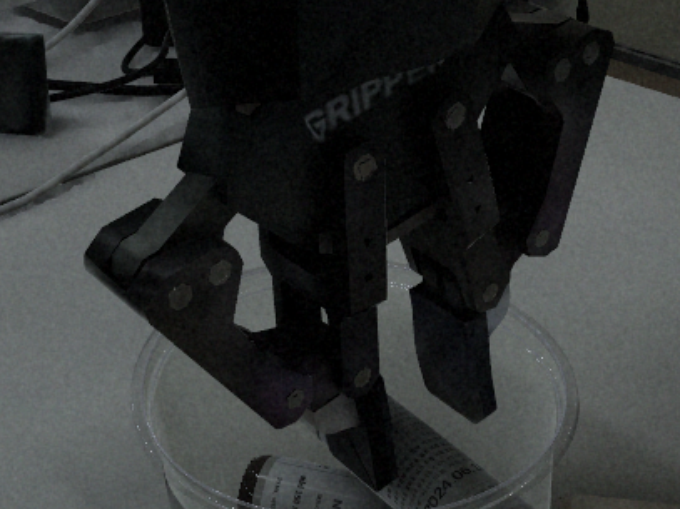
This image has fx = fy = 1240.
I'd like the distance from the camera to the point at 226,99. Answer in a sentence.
It's 24.1 cm away.
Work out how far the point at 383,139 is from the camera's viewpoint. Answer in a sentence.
That's 26.8 cm.
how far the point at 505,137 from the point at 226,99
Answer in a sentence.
The distance is about 9.9 cm.
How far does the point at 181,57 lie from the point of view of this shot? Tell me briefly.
Approximately 25.0 cm.
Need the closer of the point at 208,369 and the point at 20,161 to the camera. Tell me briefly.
the point at 208,369
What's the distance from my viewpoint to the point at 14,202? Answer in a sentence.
It's about 57.1 cm away.
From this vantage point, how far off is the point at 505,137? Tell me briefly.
Close to 31.7 cm.
